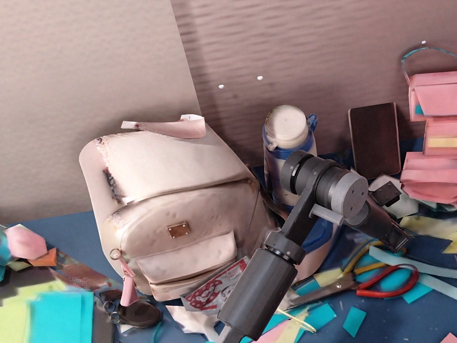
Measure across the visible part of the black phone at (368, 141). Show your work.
Physical size ≈ 7.4 cm
Edge pixels: (352, 144), (398, 138)
Size in pixels = √((398 − 352)² + (144 − 138)²) = 46 px
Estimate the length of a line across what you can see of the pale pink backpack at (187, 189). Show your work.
Physical size ≈ 23.3 cm
Edge pixels: (99, 236), (242, 161)
Size in pixels = √((242 − 99)² + (236 − 161)²) = 161 px
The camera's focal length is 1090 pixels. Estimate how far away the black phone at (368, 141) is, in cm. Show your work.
Depth = focal length × physical size ÷ size in pixels = 1090 × 7.4 ÷ 46 = 175.3 cm
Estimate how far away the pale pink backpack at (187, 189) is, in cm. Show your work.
Depth = focal length × physical size ÷ size in pixels = 1090 × 23.3 ÷ 161 = 157.7 cm
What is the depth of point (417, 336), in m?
1.60
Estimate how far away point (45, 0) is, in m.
1.38
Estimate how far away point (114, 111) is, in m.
1.59
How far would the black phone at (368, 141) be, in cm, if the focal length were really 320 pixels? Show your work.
Depth = focal length × physical size ÷ size in pixels = 320 × 7.4 ÷ 46 = 51.5 cm
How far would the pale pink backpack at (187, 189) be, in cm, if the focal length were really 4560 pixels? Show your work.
Depth = focal length × physical size ÷ size in pixels = 4560 × 23.3 ÷ 161 = 659.9 cm
